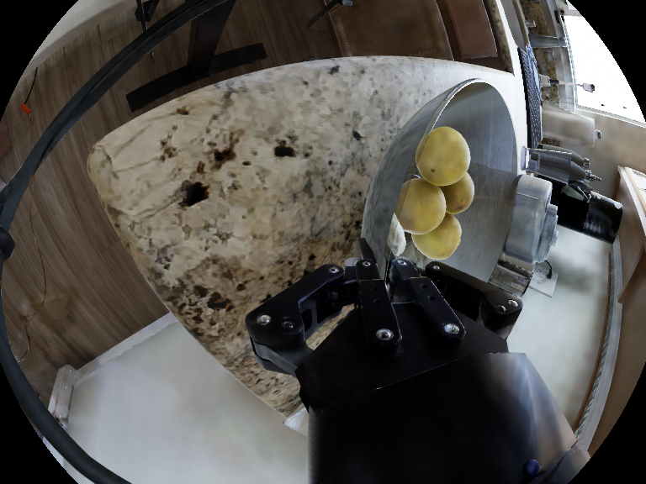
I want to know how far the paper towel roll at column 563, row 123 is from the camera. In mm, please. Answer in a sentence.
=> The estimated depth of the paper towel roll at column 563, row 123 from the camera is 567 mm.
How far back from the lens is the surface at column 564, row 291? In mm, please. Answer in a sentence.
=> The z-distance from the camera to the surface at column 564, row 291 is 494 mm.
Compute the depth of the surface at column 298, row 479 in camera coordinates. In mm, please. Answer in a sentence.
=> The picture puts the surface at column 298, row 479 at a depth of 349 mm.
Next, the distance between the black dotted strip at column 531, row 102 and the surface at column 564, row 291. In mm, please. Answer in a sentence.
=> Between the black dotted strip at column 531, row 102 and the surface at column 564, row 291, the distance is 673 mm.
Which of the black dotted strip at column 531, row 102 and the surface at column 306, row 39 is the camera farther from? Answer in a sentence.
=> Seen from the camera, of the black dotted strip at column 531, row 102 and the surface at column 306, row 39 the further one is the surface at column 306, row 39.
